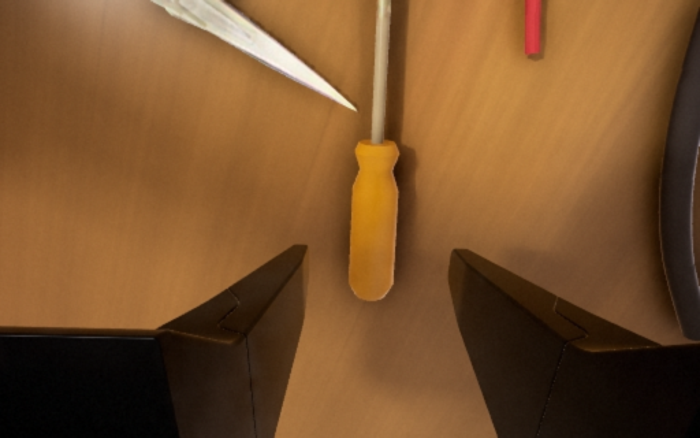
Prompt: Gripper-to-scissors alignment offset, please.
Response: 3.5 cm left, 5.9 cm up

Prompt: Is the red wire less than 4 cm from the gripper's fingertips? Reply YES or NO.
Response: NO

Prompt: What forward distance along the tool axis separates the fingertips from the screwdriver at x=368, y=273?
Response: 2.0 cm

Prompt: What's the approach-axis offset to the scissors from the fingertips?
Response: 3.2 cm

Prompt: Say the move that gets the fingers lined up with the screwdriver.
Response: 0.2 cm left, 1.5 cm down

